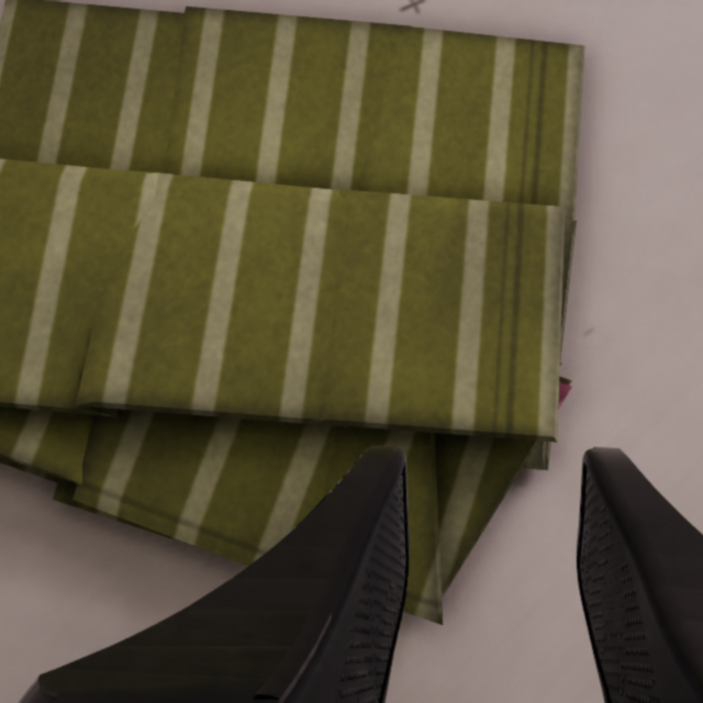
Distance and direction, both horizontal and vertical, from the gripper's aim to the spot at 677,12?
Move 6.9 cm to the right and 7.7 cm up to align with the spot at 677,12.

Report fingertip-to-spot at 134,433 range.
It measures 15.0 cm.

What forward distance along the gripper's pointing direction separates the fingertips from the spot at 677,12?
It's 20.6 cm.

